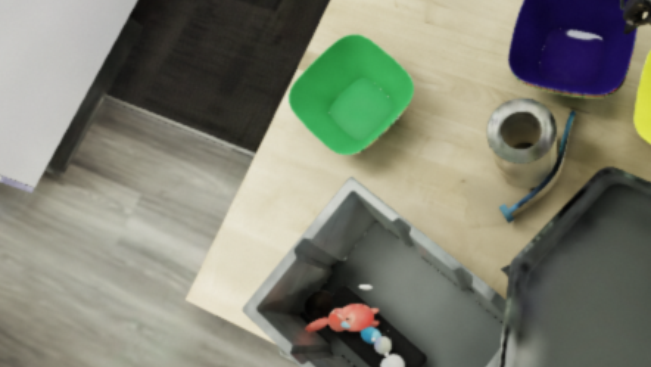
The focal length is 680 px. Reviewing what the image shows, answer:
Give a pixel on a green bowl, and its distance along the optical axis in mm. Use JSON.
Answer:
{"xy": [363, 98], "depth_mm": 1295}

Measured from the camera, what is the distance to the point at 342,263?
121.3 cm

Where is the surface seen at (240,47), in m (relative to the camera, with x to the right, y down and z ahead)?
(-0.302, -0.489, 2.480)

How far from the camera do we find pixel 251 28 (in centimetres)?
248.9

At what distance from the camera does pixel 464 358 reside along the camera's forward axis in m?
1.106

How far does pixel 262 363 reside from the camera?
2.148 m

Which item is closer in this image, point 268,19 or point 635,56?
point 635,56

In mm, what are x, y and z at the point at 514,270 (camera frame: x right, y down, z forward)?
(240, 110, 852)

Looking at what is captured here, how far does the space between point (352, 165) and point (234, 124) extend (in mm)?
1202

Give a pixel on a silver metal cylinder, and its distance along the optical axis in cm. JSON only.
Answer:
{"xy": [528, 168], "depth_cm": 104.4}

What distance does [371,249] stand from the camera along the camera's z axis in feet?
3.946

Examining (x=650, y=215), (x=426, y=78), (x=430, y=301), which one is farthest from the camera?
(x=426, y=78)

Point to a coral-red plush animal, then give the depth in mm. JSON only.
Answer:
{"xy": [352, 316], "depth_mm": 1110}

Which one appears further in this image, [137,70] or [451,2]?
[137,70]

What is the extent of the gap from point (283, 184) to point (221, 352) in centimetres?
106.5

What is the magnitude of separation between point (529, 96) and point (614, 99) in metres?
0.148

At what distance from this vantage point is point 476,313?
3.669ft

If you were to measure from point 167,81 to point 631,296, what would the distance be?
202.4 centimetres

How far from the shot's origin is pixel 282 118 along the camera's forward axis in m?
1.342

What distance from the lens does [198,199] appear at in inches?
93.28

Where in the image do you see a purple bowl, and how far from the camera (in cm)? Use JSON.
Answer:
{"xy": [558, 49], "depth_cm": 117.9}
